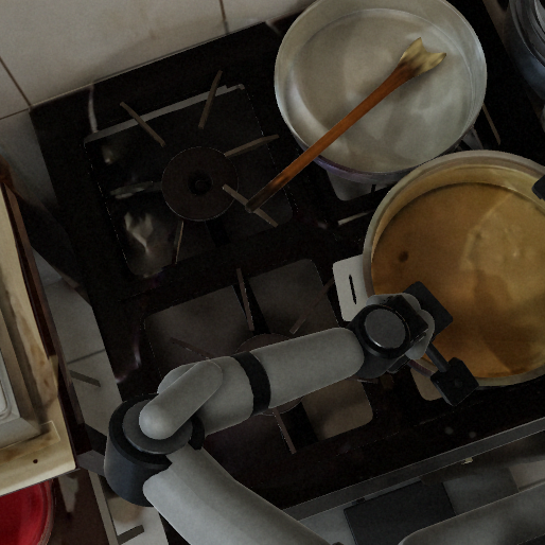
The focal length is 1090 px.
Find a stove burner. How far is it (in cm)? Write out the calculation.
Location: (196, 204)
Opposite edges: (161, 184), (238, 184)
Size in pixels = 238 - 161 = 77 px
Real size ≈ 11.8 cm
Distance from the camera = focal length · real size / size in pixels = 1090 · 11.8 / 77 = 167.0 cm
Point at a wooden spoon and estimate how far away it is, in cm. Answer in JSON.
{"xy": [412, 59], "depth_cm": 162.1}
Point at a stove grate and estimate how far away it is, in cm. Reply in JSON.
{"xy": [172, 275], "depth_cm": 159.6}
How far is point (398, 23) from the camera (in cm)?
165.0
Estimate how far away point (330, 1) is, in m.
1.62
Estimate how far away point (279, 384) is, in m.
1.07
